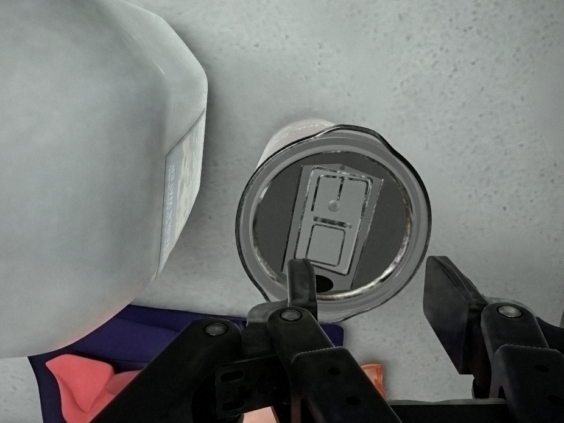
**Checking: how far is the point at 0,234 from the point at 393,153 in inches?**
Approx. 6.0 in.

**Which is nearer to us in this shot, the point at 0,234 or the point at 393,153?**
The point at 0,234.

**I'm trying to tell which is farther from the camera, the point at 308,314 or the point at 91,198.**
The point at 91,198.

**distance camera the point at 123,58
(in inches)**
Approx. 6.8 in.

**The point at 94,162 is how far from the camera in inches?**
Approx. 6.2 in.

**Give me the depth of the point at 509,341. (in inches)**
Approx. 4.3 in.

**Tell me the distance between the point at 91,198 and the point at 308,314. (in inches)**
Approx. 3.3 in.

